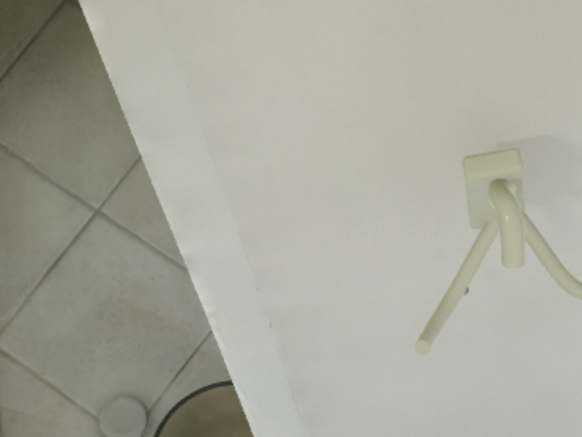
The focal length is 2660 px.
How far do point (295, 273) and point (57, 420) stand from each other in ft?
2.603

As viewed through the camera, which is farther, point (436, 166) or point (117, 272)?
point (117, 272)

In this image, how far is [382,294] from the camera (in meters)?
0.911

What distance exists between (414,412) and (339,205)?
22.8 centimetres

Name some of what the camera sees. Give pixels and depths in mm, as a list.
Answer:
- small white cap [128,426]: 1642 mm

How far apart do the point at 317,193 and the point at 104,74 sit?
92.7 cm

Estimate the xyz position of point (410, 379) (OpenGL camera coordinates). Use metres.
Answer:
(0.045, -0.061, -1.002)

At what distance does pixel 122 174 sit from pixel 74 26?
111mm

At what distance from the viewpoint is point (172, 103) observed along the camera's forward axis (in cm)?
74.0

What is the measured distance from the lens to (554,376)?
3.371 feet

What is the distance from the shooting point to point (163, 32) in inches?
27.47

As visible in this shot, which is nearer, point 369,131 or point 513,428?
point 369,131

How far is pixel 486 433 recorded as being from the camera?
42.63 inches

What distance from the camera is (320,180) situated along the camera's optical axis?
0.809 meters

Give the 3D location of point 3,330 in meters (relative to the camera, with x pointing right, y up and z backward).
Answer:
(-0.181, -0.071, -1.676)

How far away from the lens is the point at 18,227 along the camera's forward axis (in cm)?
170.0

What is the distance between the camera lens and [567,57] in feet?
2.478

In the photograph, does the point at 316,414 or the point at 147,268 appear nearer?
the point at 316,414
